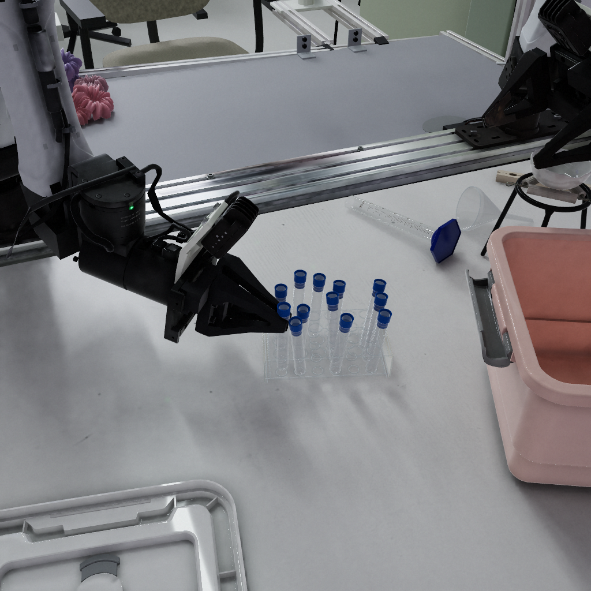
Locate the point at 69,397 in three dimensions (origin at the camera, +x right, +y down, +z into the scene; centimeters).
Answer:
(-22.4, 10.1, 62.4)

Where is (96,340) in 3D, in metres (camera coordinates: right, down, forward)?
(-0.217, 0.049, 0.686)

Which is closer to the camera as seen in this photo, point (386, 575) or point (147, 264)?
point (386, 575)

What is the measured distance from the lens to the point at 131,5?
2101 mm

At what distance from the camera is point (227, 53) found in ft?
7.081

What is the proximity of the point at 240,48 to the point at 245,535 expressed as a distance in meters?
1.990

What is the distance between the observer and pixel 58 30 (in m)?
1.379

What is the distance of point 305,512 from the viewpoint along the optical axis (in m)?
0.531

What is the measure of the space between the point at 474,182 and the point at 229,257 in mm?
512

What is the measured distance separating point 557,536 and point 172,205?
61.5 cm

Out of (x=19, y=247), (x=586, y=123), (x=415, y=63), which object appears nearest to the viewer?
(x=586, y=123)

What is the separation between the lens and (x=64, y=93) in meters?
0.562

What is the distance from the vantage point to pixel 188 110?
114.3 cm

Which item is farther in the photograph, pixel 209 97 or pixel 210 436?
pixel 209 97

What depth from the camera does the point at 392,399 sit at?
2.056ft

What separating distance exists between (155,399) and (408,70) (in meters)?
0.961

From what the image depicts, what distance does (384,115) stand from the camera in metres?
1.137
